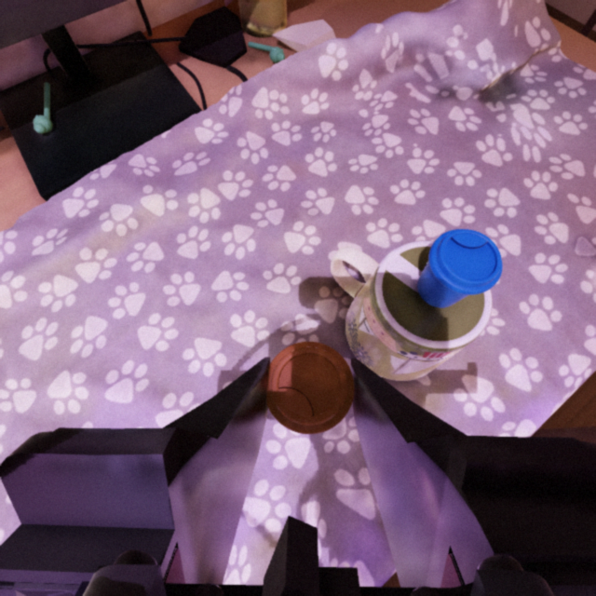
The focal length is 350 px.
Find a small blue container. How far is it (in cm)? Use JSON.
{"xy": [467, 254], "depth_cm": 18.6}
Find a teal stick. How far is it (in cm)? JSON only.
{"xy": [41, 123], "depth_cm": 38.4}
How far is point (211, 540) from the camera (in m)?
0.08
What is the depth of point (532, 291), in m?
0.32
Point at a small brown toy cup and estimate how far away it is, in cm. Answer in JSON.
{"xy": [318, 388], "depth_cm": 12.7}
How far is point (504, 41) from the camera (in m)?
0.41
